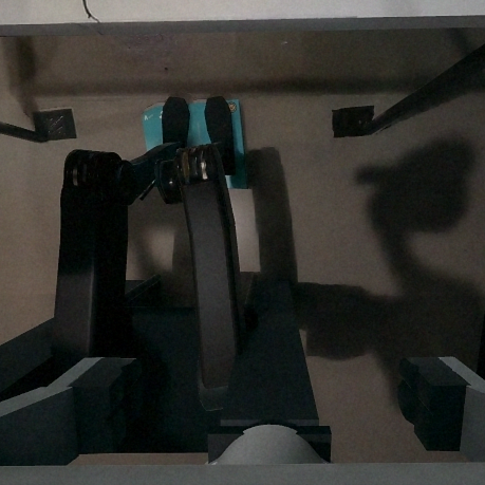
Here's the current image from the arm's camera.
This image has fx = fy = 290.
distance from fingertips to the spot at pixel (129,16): 41.5cm
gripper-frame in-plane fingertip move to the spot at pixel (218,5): left 5.7cm, up 27.8cm
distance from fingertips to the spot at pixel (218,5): 39.6cm
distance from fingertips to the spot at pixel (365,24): 41.1cm
